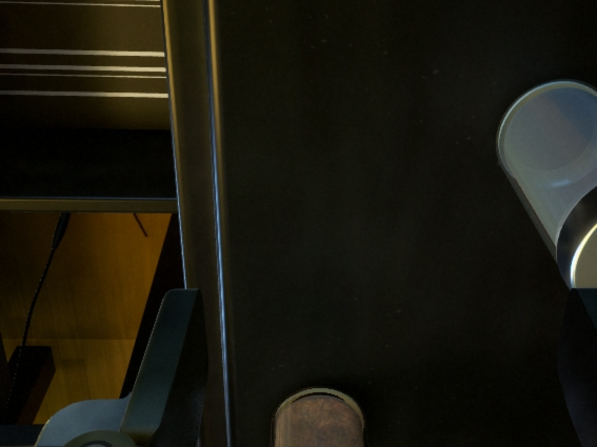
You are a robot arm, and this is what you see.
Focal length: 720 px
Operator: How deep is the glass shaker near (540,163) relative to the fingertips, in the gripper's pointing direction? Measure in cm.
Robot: Still 7.8 centimetres.
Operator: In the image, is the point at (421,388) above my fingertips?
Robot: No.
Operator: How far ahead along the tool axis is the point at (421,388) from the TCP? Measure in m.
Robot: About 0.122 metres along the axis.
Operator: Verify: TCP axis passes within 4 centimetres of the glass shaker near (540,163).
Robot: No
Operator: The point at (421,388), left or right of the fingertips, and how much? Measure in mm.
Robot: 29 millimetres to the right, more or less.
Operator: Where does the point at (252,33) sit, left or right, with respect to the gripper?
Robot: Should be left.
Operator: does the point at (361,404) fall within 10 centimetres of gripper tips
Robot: No
